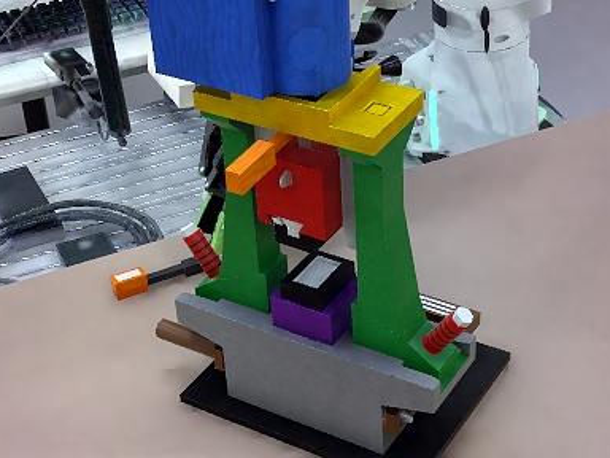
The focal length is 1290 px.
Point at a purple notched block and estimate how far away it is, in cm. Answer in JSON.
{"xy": [324, 301], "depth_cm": 93.1}
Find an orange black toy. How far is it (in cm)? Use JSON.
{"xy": [126, 288], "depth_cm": 115.1}
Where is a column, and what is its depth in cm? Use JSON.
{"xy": [404, 323], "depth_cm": 91.1}
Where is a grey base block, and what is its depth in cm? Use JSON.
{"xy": [312, 411], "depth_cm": 98.1}
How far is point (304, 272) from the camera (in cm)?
95.1
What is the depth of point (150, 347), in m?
1.099
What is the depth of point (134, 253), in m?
1.215
